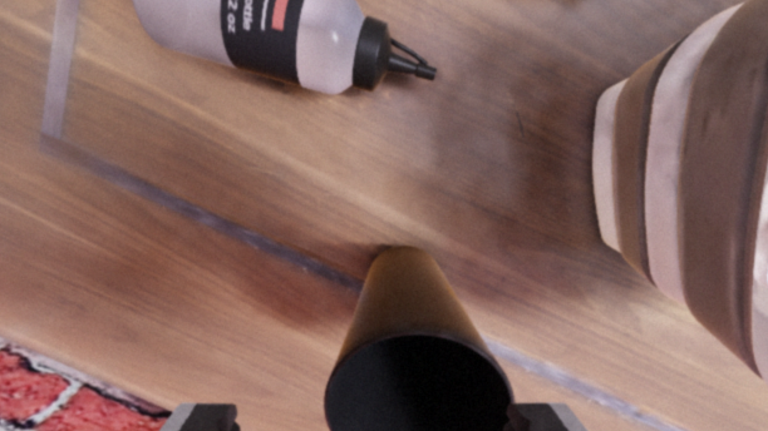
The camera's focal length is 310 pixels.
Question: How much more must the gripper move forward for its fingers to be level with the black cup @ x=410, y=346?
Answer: 15.0 centimetres

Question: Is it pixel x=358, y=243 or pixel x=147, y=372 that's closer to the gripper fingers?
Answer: pixel x=358, y=243

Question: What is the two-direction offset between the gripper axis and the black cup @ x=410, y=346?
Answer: right by 3.6 centimetres / down by 8.3 centimetres

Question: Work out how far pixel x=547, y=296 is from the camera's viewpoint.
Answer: 30.2 centimetres

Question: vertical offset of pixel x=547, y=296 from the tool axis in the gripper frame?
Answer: down by 6.2 centimetres

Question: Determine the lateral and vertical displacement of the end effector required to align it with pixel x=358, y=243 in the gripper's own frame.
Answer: left by 0.9 centimetres / down by 1.4 centimetres

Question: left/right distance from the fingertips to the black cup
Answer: right by 3.6 centimetres

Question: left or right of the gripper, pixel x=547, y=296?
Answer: right

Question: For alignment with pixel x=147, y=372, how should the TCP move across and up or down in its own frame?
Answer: left by 26.1 centimetres / down by 18.0 centimetres

